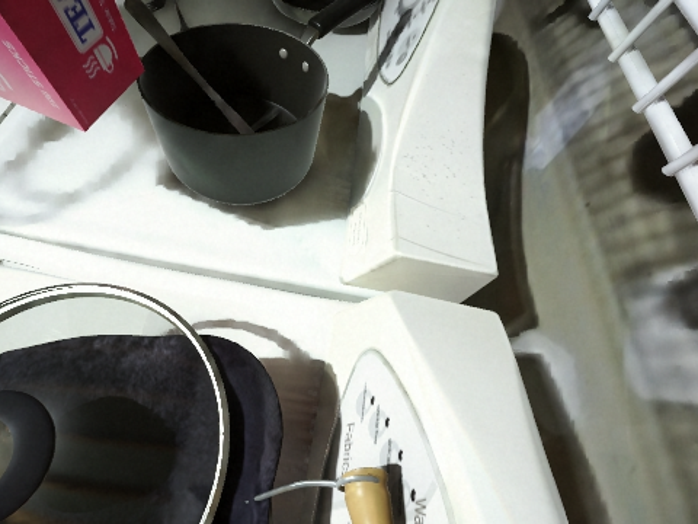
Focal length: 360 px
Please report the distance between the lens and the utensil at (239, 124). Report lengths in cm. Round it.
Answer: 39
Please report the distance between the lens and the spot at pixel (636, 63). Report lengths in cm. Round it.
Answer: 12
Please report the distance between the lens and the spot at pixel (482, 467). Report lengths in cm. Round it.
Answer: 20
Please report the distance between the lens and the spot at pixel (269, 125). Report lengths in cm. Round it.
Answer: 47
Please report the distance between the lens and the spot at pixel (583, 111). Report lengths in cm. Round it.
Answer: 60
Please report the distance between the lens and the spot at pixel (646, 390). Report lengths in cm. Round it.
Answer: 44
